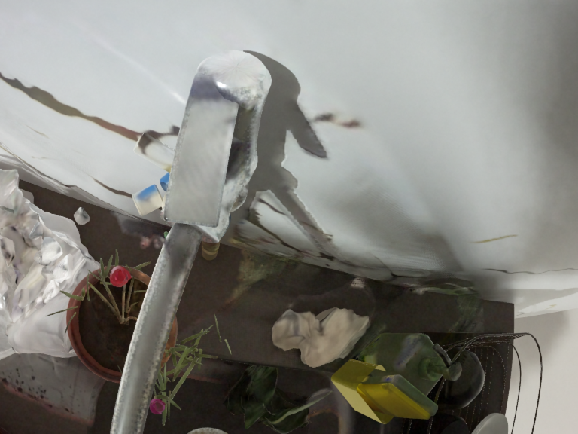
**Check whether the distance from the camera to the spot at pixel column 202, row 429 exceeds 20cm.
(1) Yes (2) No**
1

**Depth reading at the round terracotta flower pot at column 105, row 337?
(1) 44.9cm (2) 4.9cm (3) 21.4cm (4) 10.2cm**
3

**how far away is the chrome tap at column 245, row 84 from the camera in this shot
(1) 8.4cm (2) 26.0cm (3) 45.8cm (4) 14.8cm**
1

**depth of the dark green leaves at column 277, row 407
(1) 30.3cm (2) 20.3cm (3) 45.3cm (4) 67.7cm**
1

